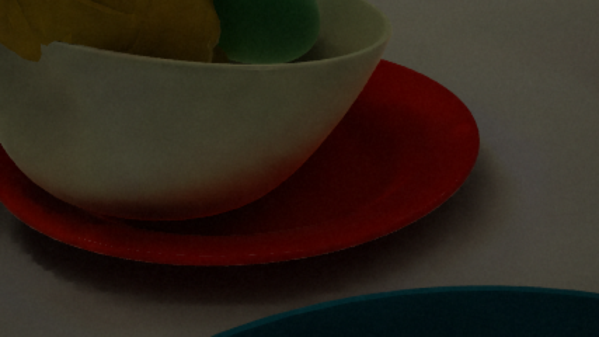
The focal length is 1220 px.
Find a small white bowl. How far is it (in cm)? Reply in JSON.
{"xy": [267, 120], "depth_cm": 19.8}
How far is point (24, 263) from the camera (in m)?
0.221
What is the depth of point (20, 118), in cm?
19.9
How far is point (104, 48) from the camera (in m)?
0.189
